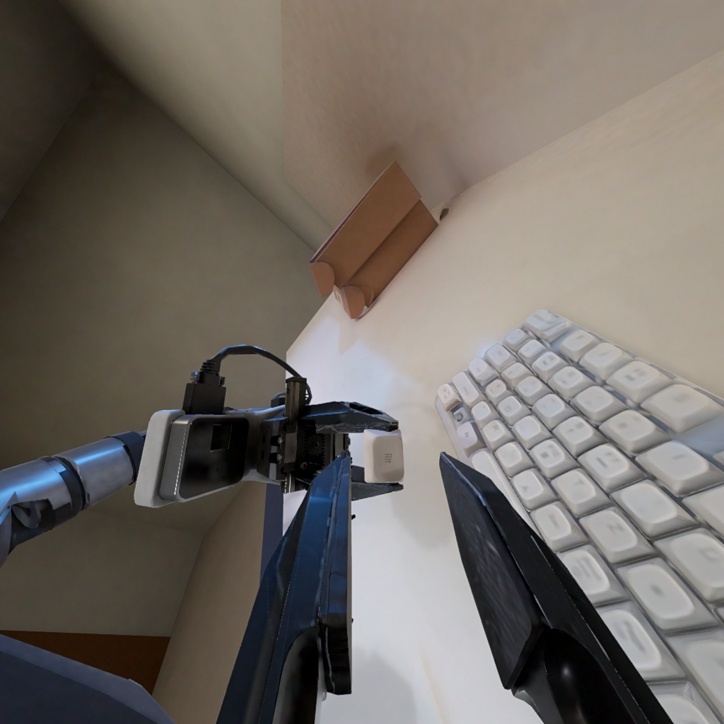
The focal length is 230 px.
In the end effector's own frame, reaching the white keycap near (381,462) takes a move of 4 millimetres left, 8 millimetres down and 6 millimetres forward.
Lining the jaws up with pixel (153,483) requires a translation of 114 millimetres left and 26 millimetres down.
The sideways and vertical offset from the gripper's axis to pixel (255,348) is 98 millimetres left and 14 millimetres up.
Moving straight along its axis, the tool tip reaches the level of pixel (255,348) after 104 millimetres.
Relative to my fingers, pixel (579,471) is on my right.
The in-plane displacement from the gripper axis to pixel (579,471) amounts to 100 millimetres right and 26 millimetres down.
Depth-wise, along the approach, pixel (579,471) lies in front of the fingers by 18 millimetres.
